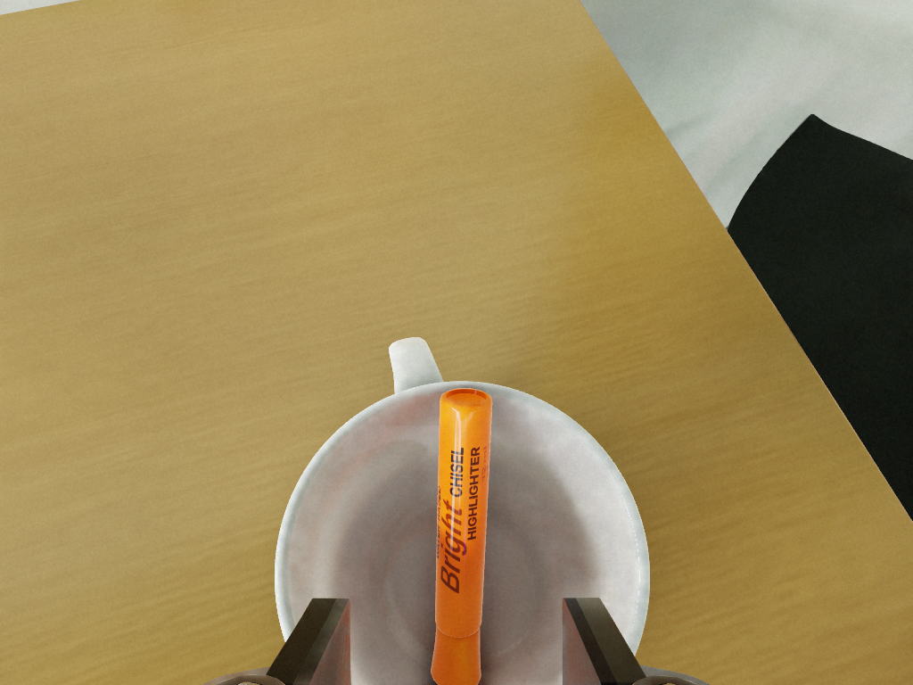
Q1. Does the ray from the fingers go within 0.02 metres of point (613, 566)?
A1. No

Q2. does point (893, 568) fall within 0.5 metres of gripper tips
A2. Yes

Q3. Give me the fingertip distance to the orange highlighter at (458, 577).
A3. 0.099 metres

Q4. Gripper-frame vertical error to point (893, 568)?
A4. 0.033 metres down

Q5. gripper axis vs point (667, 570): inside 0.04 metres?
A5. No

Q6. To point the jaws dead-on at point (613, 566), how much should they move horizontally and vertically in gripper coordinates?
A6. 0.053 metres to the right, 0.011 metres down

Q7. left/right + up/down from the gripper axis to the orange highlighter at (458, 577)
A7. 0.001 metres to the right, 0.018 metres down

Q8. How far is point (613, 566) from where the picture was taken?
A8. 0.220 metres

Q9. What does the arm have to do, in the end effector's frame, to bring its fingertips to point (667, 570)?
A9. 0.094 metres to the right, 0.034 metres down, 0.157 metres forward

